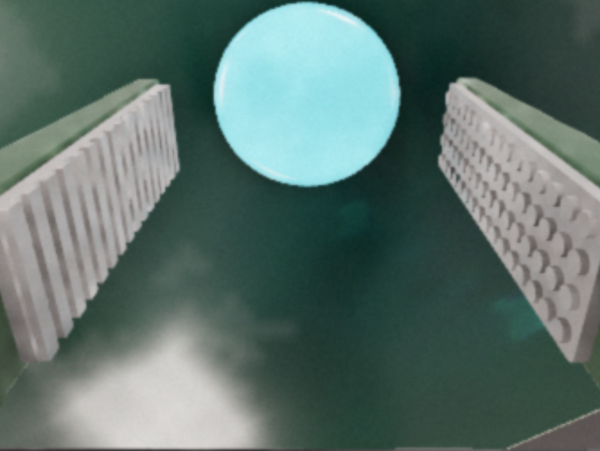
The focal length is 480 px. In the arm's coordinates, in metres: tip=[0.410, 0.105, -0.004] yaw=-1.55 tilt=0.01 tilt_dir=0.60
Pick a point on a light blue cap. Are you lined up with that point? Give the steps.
Light blue cap: at (308, 126)
Spot straight below the gripper: (308, 109)
Gap right in the image ≈ 0.000 m
Gap up in the image ≈ -0.005 m
Image right, in the arm's axes = (cos(yaw), sin(yaw)) = (cos(-1.55), sin(-1.55)) = (0.021, -1.000)
Image up, in the arm's axes = (-sin(yaw), cos(yaw)) = (1.000, 0.021)
Move = gap right × image right + gap up × image up = 0.000 × (0.021, -1.000) + (-0.005) × (1.000, 0.021) = (-0.005, 0.000) m
Target = tip + move = (0.410, 0.105) + (-0.005, 0.000) = (0.405, 0.105) m
Length of the move = √((-0.005)² + 0.000²) = 0.005 m
Lined up (within 0.02 m)? 0.005 < 0.02, so yes
